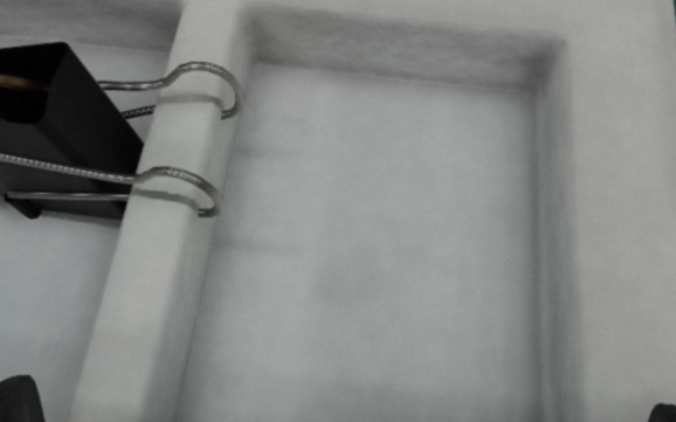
how far away is the surface at x=309, y=68 from the camera in this shot
Measure in centimeters. Tell me briefly. The surface at x=309, y=68 is at a depth of 18.4 cm.
how far away is the surface at x=372, y=247 from the camera in this shot
Measure in centimeters. Tell me briefly. The surface at x=372, y=247 is at a depth of 16.1 cm.
how far away is the surface at x=390, y=45 from the camera in this shot
Measure in centimeters. Tell me briefly. The surface at x=390, y=45 is at a depth of 17.1 cm.
how far away is the surface at x=107, y=240 from the camera in this shot
Measure in centimeters. Tell me briefly. The surface at x=107, y=240 is at a depth of 16.1 cm.
how far away is the surface at x=612, y=218 from the camera in this shot
Measure in centimeters. Tell me briefly. The surface at x=612, y=218 is at a depth of 13.7 cm.
how far away is the surface at x=49, y=102 from the camera in this shot
Measure in centimeters. Tell me briefly. The surface at x=49, y=102 is at a depth of 12.4 cm.
